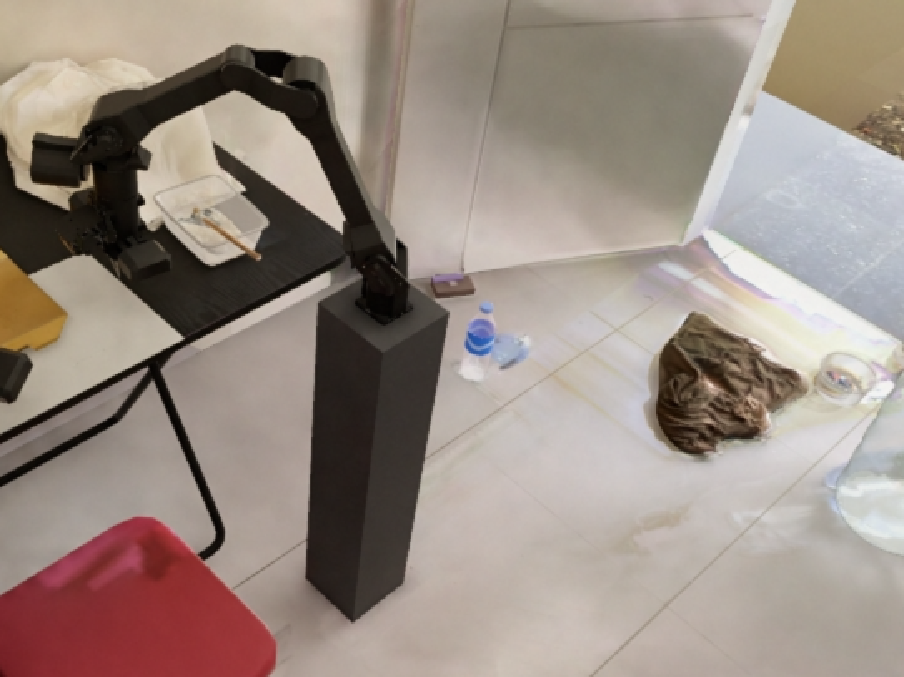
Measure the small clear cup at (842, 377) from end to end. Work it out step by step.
Real size ≈ 14.6 cm
Edge pixels: (819, 369), (877, 389)
Size in the image = sqrt((877 - 819)^2 + (389 - 369)^2) = 61 px
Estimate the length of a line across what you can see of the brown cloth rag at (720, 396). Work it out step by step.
Real size ≈ 33.2 cm
Edge pixels: (660, 353), (770, 432)
Size in the image = sqrt((770 - 660)^2 + (432 - 353)^2) = 135 px
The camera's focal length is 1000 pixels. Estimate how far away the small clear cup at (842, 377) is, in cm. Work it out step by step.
Distance = focal length * real size / size in the image = 1000 * 14.6 / 61 = 239.3 cm
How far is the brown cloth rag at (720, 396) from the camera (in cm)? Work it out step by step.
Distance = focal length * real size / size in the image = 1000 * 33.2 / 135 = 245.9 cm
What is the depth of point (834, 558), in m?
2.196
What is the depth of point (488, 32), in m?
2.245
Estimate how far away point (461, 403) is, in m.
2.405
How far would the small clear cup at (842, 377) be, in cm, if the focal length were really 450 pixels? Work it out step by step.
Distance = focal length * real size / size in the image = 450 * 14.6 / 61 = 107.7 cm
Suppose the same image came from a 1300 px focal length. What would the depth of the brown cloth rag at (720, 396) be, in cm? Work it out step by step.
Distance = focal length * real size / size in the image = 1300 * 33.2 / 135 = 319.7 cm
